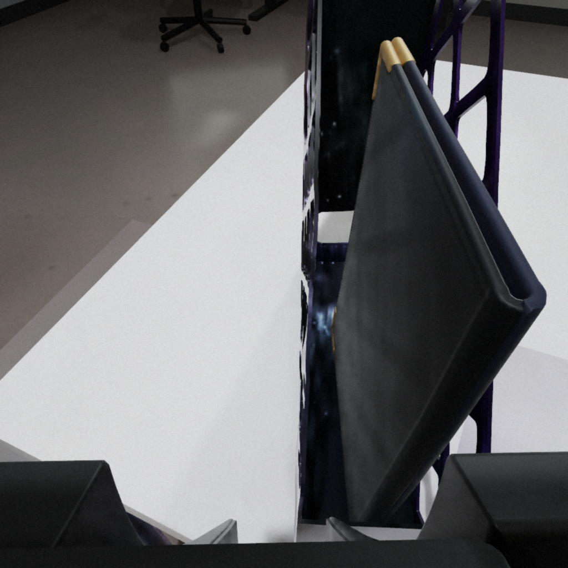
[request] Tell me the distance from the viewpoint to the black notebook at (460, 295). Answer in a sentence.
[reply] Measured from the camera, the black notebook at (460, 295) is 4.3 inches away.
[request] What's the depth of pixel (116, 257) in this frame? Answer in a sentence.
[reply] The estimated depth of pixel (116, 257) from the camera is 59.3 inches.
[request] Pixel (458, 44) and pixel (243, 427): which of them is farther from the lens? Answer in a sentence.
[reply] Depth comparison of pixel (458, 44) and pixel (243, 427): the farther is pixel (243, 427).
[request] What's the distance to pixel (214, 155) from the camera position? Answer in a sentence.
[reply] The range from the camera to pixel (214, 155) is 76.6 inches.
[request] Need to know how much deeper pixel (465, 437) is than pixel (427, 380). Answer in a sentence.
[reply] The front-to-back separation from pixel (427, 380) back to pixel (465, 437) is 6.3 inches.
[request] What distance is there between pixel (195, 374) and the black notebook at (460, 295)? Answer in a sentence.
[reply] The black notebook at (460, 295) lies at a distance from pixel (195, 374) of about 10.0 inches.
[request] How far is pixel (195, 374) from where the picture was taken? Answer in a sentence.
[reply] The camera is separated from pixel (195, 374) by 12.9 inches.
[request] Give the 3D distance separating pixel (116, 257) and pixel (427, 380). Answer in a sentence.
[reply] The direct distance between pixel (116, 257) and pixel (427, 380) works out to 59.7 inches.
